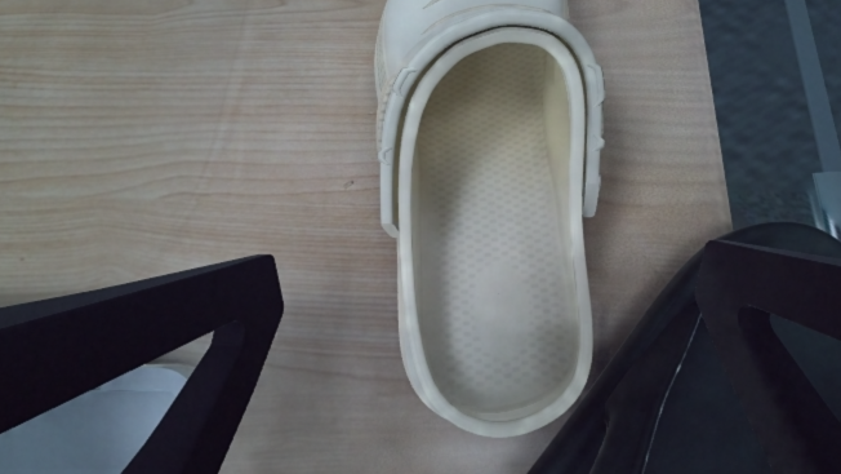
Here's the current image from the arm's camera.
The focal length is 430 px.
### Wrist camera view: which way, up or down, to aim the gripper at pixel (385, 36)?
up

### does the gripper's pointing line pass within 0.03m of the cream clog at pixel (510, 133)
yep

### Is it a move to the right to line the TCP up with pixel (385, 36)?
nope

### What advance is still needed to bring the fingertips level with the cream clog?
approximately 0.138m

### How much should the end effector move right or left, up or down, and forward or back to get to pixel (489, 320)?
right 0.002m / down 0.071m / forward 0.075m

